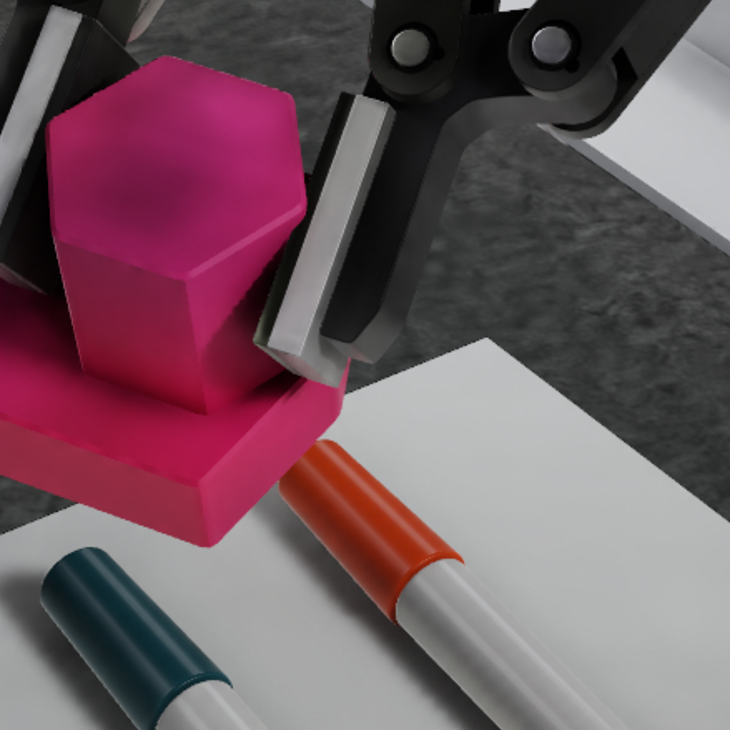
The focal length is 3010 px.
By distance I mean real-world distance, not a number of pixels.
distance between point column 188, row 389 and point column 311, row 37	176.9 cm
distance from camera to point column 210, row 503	42.3 cm
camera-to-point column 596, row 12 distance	40.0 cm
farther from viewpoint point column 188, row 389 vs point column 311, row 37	point column 311, row 37
